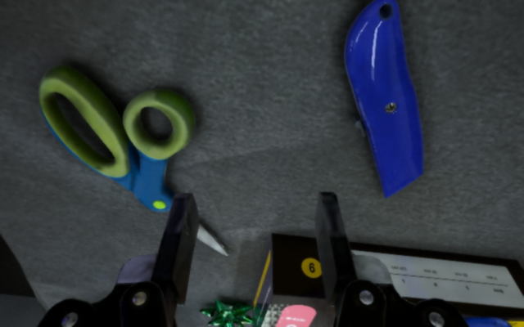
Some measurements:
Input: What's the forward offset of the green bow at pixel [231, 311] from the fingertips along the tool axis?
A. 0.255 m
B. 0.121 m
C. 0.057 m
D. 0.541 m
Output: C
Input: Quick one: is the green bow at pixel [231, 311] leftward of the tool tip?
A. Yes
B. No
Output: A
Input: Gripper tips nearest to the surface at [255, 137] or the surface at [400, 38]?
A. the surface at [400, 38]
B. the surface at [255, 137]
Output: B
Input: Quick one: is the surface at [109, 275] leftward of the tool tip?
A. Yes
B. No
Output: A
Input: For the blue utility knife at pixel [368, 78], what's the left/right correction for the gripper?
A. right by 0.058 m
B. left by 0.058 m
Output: A
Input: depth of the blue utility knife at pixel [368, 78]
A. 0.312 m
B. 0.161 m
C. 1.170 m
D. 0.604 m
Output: B
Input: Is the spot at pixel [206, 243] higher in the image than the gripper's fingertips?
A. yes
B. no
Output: B
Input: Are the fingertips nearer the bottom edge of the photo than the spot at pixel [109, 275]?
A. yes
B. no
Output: B
